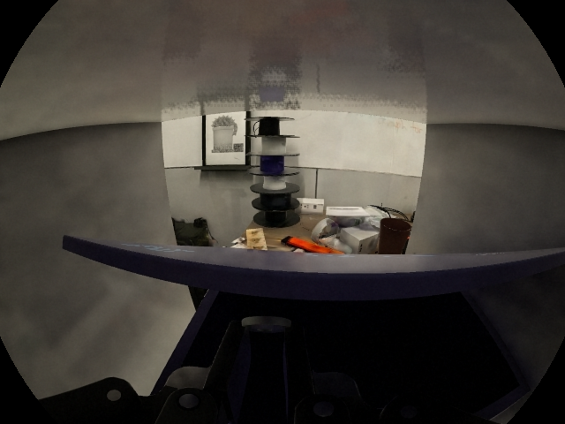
Query: What's the camera's distance to the filament spool seen at column 283, row 186?
A: 82 cm
B: 39 cm
C: 19 cm
Result: A
Query: What's the camera's distance to the silver disc seen at column 263, row 326?
A: 7 cm
B: 4 cm
C: 1 cm
D: 2 cm
Result: A
Query: What's the camera's distance to point column 270, row 386?
A: 14 cm
B: 19 cm
C: 28 cm
D: 40 cm
Result: A
Query: What's the camera's distance to point column 203, row 352?
A: 9 cm
B: 27 cm
C: 46 cm
D: 16 cm
Result: A
Query: What's the camera's distance to point column 478, row 185?
A: 7 cm
B: 10 cm
Result: B
Query: What's the camera's distance to point column 375, row 117?
A: 129 cm
B: 86 cm
C: 194 cm
Result: B
Query: What's the depth to point column 412, row 379?
A: 12 cm
B: 25 cm
Result: A
